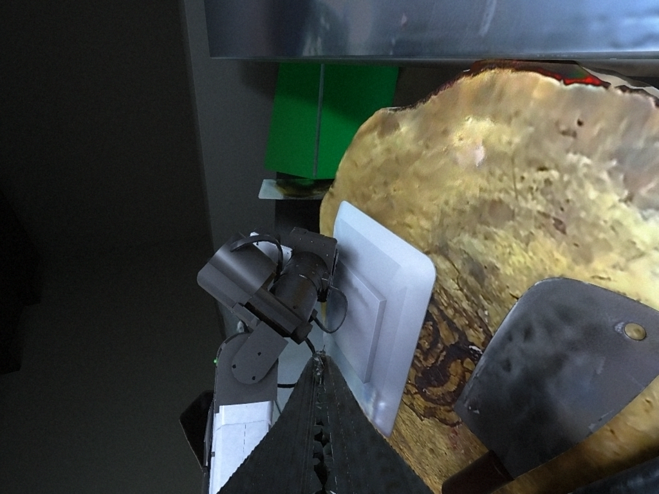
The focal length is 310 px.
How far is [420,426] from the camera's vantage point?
0.45 m

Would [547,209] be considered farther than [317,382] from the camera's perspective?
Yes

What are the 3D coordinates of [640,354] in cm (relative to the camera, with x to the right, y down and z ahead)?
(21.6, 7.5, 21.7)

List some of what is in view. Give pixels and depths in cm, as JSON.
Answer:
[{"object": "steel cleaver", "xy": [520, 382], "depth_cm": 29.4}]

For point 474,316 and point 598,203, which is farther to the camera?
point 474,316

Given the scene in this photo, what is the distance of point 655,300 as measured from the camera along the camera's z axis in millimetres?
212

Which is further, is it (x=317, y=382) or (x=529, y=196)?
(x=529, y=196)

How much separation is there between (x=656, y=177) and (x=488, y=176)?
0.12 meters

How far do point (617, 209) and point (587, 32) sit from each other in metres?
0.13

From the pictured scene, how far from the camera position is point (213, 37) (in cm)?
161.6

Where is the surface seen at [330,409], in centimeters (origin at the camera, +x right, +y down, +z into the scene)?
(0.0, 3.2, 6.1)

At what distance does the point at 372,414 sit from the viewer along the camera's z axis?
1.727ft

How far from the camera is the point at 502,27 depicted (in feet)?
0.89

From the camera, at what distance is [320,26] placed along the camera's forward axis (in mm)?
568

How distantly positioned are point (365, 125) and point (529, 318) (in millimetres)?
341

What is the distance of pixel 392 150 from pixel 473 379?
0.983 feet

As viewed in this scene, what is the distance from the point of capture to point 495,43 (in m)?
0.28

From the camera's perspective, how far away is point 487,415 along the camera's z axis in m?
0.33
